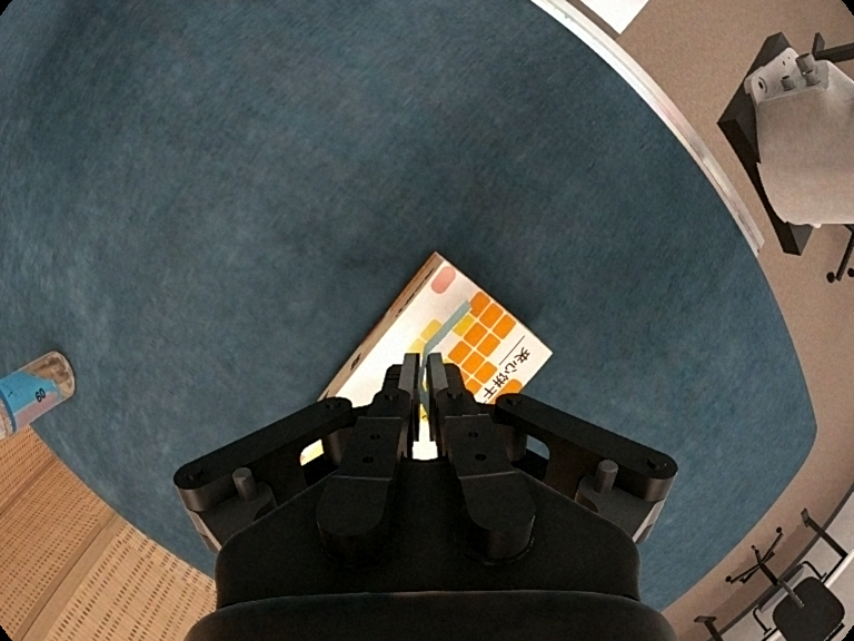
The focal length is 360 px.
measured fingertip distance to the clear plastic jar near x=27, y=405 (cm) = 37.2
